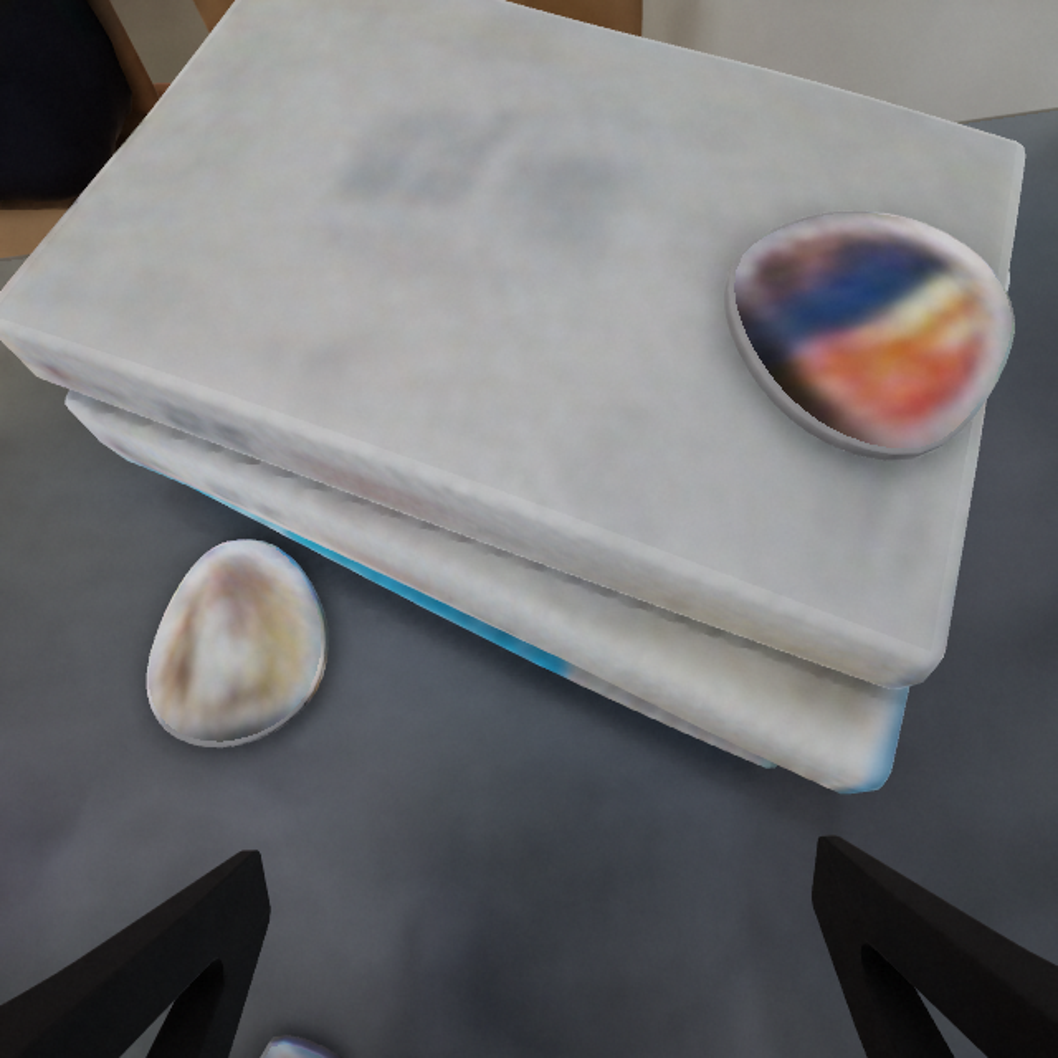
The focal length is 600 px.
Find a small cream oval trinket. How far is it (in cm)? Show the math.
Position in the image: (262, 635)
Edge pixels: (165, 611), (317, 687)
Size in pixels = √((317 - 165)² + (687 - 611)²) = 170 px
Real size ≈ 5.7 cm
Distance = focal length × real size / size in pixels = 600 × 5.7 / 170 = 20.1 cm
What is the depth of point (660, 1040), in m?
0.17
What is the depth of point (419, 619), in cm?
20.1
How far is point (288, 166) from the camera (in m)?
0.16
